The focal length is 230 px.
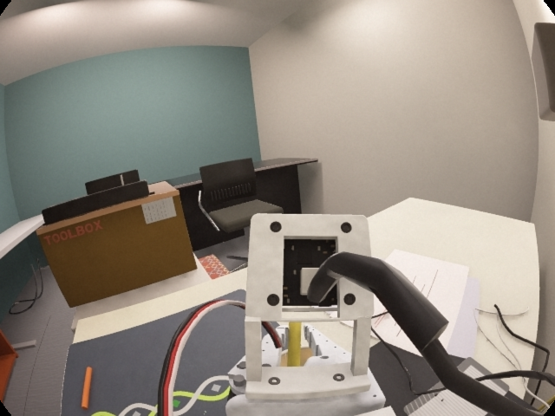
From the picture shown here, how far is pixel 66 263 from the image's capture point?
0.386 metres

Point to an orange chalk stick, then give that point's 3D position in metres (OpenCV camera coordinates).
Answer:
(88, 381), at (-0.280, 0.257, 0.191)

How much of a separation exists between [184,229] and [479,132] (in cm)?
182.6

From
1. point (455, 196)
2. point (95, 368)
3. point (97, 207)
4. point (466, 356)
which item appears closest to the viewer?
point (466, 356)

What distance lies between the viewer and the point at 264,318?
7.6cm

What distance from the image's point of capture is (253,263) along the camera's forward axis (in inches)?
3.32

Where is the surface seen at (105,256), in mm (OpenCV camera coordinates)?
(-414, 116, 445)

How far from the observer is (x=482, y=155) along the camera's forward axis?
3.773ft

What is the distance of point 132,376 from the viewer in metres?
0.229

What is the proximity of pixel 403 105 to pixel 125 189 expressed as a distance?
1953 millimetres

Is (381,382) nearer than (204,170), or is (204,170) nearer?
(381,382)

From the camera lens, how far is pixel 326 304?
3.21 inches

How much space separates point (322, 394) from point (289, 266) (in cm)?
5.2

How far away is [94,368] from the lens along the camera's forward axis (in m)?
0.225

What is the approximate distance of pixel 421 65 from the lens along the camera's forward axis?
131.6cm

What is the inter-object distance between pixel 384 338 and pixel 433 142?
1729 millimetres

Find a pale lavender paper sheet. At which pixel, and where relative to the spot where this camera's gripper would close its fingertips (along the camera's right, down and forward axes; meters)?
(466,342), offset (0.268, 0.103, 0.054)

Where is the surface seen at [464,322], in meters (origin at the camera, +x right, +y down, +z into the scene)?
(0.295, 0.181, 0.252)

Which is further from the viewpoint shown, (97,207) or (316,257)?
(97,207)
